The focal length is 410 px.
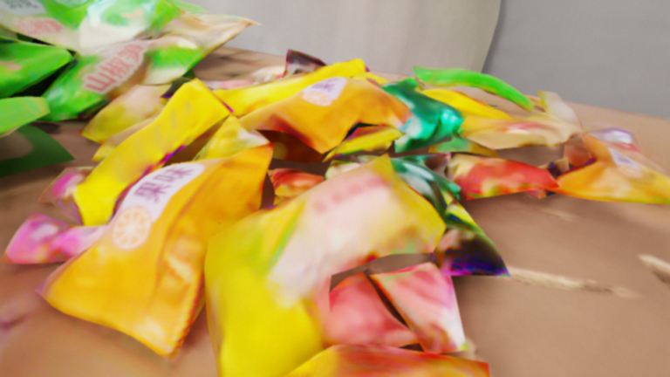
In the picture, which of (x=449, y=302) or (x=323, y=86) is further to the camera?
(x=323, y=86)

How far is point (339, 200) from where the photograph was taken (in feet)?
0.364

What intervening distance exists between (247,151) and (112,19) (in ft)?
0.579

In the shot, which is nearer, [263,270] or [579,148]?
[263,270]

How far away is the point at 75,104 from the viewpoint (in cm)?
21.9

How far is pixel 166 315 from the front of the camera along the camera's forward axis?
10.5 cm

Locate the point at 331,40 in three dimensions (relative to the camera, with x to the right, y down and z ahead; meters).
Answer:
(-0.008, -0.314, 0.877)

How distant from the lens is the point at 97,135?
0.206m

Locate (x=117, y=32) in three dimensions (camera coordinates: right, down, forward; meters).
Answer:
(-0.134, -0.096, 0.254)

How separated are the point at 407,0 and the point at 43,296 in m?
1.149

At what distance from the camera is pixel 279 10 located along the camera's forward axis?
2.346ft

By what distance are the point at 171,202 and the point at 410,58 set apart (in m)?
1.205

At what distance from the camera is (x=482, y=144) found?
16.5cm

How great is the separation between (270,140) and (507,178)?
106 mm

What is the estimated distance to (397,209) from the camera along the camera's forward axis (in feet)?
0.377

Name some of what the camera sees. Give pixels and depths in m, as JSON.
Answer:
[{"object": "long green packet", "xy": [495, 86], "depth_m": 0.211}]

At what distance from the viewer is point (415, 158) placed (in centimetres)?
19.2
